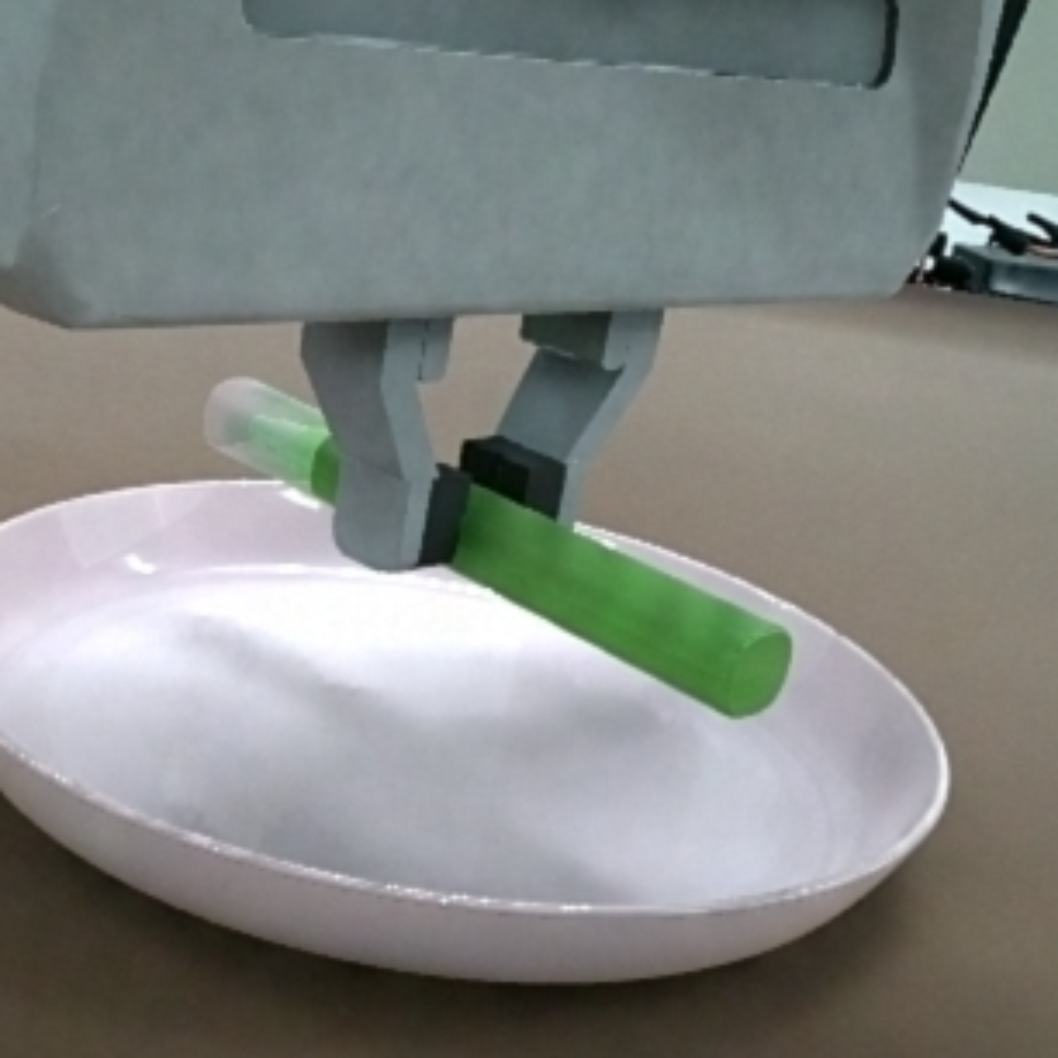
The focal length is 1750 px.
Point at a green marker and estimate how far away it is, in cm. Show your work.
Position in the image: (589, 575)
Edges: (598, 648), (639, 560)
Size in the image = sqrt((639 - 598)^2 + (648 - 560)^2) = 97 px
Physical size ≈ 1.5 cm
Depth = focal length * physical size / size in the image = 1750 * 1.5 / 97 = 27.1 cm
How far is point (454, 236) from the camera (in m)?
0.26
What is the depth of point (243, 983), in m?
0.25
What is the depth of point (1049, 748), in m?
0.37
